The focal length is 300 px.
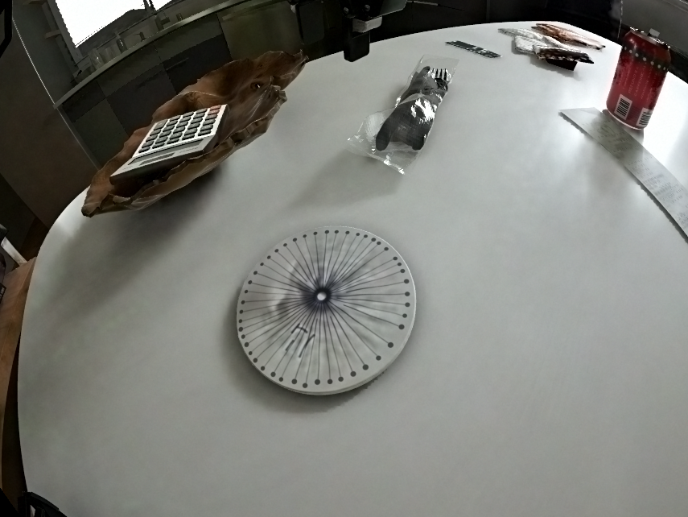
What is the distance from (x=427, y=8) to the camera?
114.6cm

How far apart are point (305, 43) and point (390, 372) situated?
0.809ft

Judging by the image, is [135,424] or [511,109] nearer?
[135,424]

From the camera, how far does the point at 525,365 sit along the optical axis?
0.126m

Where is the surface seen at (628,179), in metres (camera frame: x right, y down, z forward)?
(0.259, -0.071, 0.177)

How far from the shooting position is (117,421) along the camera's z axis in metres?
0.141

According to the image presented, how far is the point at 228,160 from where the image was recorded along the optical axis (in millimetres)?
278

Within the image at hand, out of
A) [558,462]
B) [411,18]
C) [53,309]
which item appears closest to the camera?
[558,462]

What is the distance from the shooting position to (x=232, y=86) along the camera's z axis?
0.355 meters

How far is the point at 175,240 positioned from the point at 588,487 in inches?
12.76

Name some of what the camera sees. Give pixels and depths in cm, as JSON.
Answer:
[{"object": "white round coaster", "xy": [339, 338], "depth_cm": 14.6}, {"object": "dark small packet", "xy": [570, 60], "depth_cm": 30.4}, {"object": "white receipt", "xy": [641, 166], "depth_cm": 18.0}, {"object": "red soda can", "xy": [641, 79], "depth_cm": 16.5}, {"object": "silver calculator", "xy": [196, 133], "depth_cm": 26.3}, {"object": "clear plastic packet", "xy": [401, 136], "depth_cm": 21.5}]

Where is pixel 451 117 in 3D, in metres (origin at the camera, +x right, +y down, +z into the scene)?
(0.104, -0.140, 0.258)

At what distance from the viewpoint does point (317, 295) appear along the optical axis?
0.534 feet

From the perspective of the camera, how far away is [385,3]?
4.93 inches

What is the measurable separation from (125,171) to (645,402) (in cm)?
41.4

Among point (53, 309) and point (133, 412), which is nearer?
point (133, 412)

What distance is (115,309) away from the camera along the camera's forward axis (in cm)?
19.5

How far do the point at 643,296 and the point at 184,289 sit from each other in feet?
1.039
